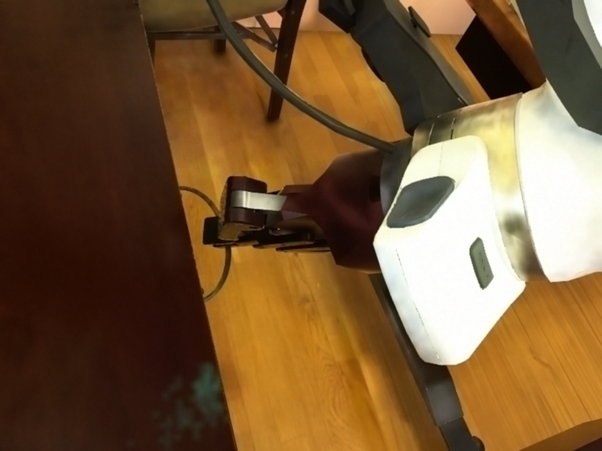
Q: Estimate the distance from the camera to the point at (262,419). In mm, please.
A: 974 millimeters.
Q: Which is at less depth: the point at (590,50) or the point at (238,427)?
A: The point at (590,50).
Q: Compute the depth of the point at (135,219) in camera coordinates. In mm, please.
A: 204 millimeters.
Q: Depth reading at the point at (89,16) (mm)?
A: 253 millimeters.
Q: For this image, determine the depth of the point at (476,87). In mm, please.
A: 1789 millimeters.
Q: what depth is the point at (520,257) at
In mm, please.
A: 191 millimeters.
